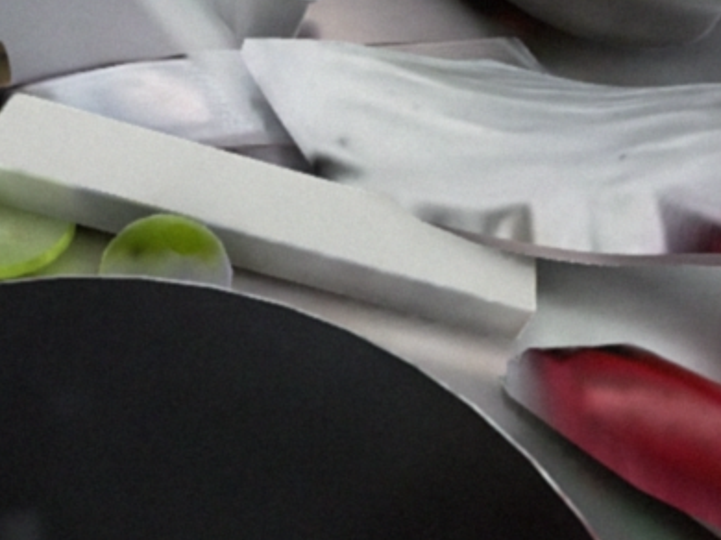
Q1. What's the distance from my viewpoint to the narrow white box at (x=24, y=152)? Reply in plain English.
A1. It's 20.2 cm away.

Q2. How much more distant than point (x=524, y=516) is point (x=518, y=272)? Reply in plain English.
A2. Estimated 13.5 cm.

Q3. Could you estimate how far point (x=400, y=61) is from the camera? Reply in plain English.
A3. Its depth is about 25.4 cm.

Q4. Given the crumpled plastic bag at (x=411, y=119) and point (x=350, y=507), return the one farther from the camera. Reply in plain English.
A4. My answer is the crumpled plastic bag at (x=411, y=119).

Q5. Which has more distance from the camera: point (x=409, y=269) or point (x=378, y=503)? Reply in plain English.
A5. It's point (x=409, y=269).

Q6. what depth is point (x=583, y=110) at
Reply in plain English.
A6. Estimated at 24.2 cm.

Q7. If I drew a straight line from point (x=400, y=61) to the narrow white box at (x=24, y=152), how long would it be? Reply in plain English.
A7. Looks like 10.8 cm.

